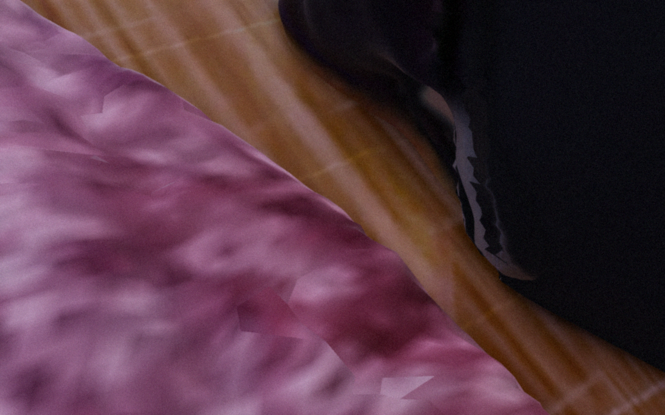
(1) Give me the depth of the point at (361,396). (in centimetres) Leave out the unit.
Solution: 13.0
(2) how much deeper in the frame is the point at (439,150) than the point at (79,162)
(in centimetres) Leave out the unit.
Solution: 7.1
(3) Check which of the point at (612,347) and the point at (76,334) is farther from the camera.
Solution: point at (612,347)
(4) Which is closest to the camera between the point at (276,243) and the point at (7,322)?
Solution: point at (7,322)
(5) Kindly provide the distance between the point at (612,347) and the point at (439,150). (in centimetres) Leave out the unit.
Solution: 7.1
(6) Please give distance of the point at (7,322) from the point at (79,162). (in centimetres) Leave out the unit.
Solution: 3.5
